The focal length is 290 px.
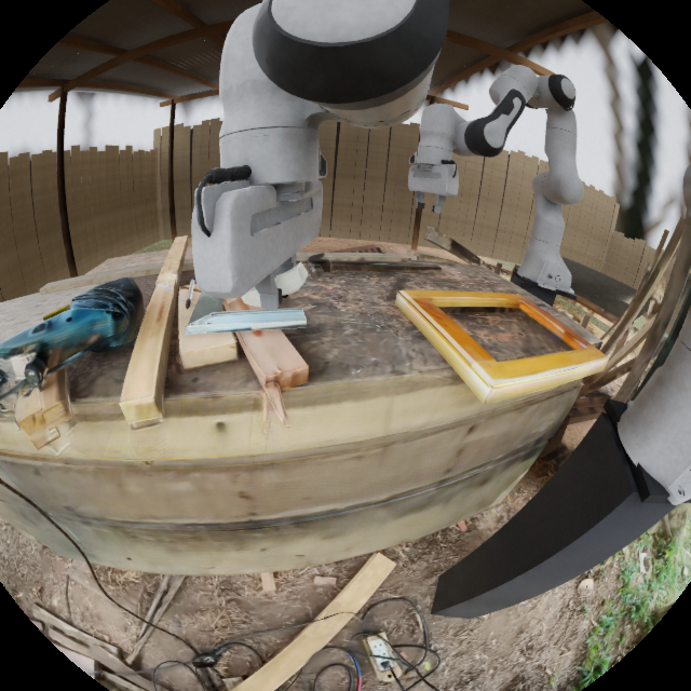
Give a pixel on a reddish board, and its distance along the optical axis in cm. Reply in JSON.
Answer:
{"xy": [286, 362], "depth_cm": 29.6}

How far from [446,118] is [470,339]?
560 mm

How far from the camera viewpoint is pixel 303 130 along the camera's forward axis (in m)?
0.180

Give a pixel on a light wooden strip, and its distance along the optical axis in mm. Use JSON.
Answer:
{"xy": [283, 661], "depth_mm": 428}

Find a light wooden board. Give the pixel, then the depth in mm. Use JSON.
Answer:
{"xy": [192, 346], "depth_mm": 297}

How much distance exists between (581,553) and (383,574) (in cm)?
66.6

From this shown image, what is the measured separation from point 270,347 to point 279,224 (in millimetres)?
142

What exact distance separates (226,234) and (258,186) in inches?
2.40

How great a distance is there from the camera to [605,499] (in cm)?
21.4

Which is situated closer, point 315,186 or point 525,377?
point 315,186

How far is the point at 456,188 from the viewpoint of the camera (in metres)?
0.560

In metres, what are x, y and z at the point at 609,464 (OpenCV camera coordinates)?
(0.333, 0.150, 0.232)

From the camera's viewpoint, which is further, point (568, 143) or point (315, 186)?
point (568, 143)

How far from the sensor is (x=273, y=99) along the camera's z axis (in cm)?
15.6

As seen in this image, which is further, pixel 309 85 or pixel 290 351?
pixel 290 351

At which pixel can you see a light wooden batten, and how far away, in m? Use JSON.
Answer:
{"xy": [154, 347], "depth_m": 0.284}

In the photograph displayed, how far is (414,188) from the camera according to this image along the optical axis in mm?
691

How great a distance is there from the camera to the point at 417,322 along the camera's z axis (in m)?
0.436

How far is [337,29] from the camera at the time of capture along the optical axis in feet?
0.216

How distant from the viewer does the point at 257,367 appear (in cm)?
28.8

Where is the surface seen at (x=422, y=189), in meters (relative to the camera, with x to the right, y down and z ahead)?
(0.199, -0.402, 0.650)
